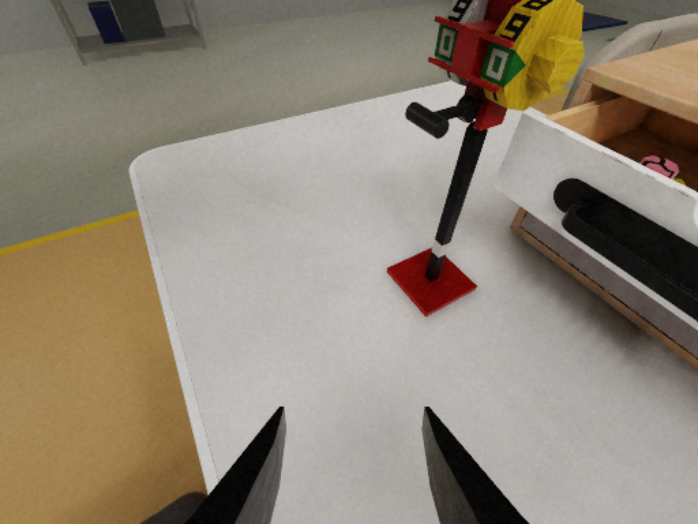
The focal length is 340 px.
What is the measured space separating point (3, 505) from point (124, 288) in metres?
0.69

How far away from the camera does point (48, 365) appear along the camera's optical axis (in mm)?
1111

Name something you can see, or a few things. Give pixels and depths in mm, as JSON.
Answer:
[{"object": "yellow wheel", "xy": [517, 77], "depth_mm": 208}, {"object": "red stand", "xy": [441, 287], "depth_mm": 396}]

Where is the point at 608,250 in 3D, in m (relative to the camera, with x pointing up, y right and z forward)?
(0.008, 0.184, 0.241)

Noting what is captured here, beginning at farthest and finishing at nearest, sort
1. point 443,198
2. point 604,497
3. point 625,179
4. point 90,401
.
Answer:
point 90,401
point 443,198
point 604,497
point 625,179

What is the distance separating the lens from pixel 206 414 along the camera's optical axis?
30.5cm

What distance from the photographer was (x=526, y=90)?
221 mm

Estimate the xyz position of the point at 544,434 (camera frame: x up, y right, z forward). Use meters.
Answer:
(-0.151, 0.171, 0.299)

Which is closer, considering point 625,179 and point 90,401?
point 625,179

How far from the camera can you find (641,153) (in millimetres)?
381

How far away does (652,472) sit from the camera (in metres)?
0.28

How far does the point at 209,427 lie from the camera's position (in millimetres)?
297

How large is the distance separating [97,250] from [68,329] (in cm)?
39.5

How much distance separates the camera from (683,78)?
31.1 centimetres

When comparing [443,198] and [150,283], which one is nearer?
[443,198]

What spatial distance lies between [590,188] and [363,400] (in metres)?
0.26

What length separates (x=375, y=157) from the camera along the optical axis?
59.7cm

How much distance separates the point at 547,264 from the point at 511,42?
321 millimetres
